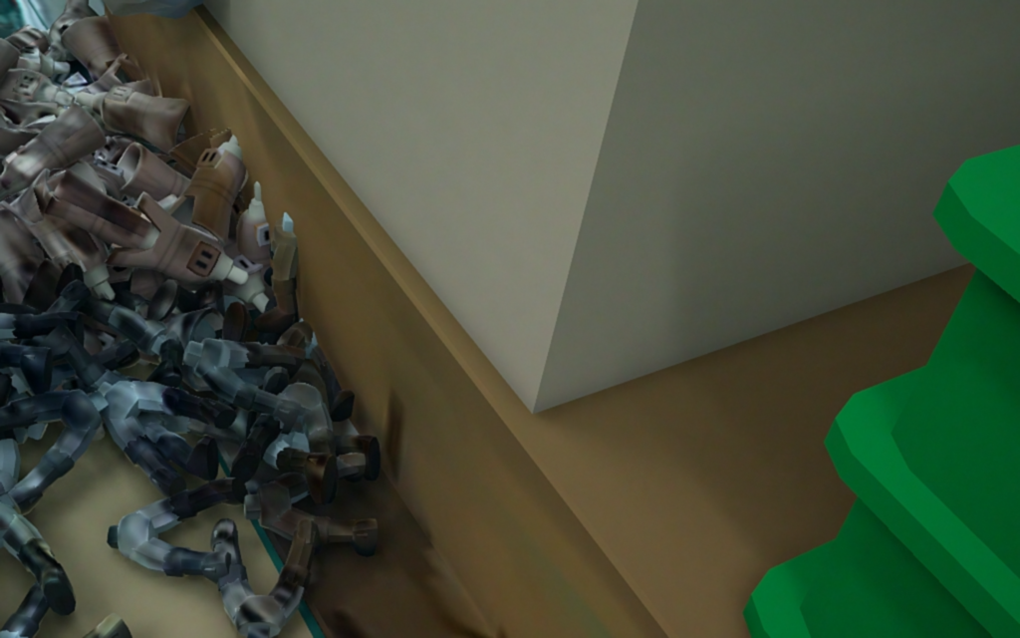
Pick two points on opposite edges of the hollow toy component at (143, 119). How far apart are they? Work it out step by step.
True size ≈ 3.9 cm
Endpoints: (91, 108), (184, 128)
Size in the image = √((184 − 91)² + (128 − 108)²) = 95 px
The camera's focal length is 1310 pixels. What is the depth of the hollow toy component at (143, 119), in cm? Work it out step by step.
Depth = focal length × true size ÷ size in the image = 1310 × 3.9 ÷ 95 = 53.8 cm
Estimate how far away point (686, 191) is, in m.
0.356
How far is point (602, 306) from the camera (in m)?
0.369
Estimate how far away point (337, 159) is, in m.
0.457
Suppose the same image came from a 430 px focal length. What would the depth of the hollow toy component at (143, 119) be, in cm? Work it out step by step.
Depth = focal length × true size ÷ size in the image = 430 × 3.9 ÷ 95 = 17.7 cm
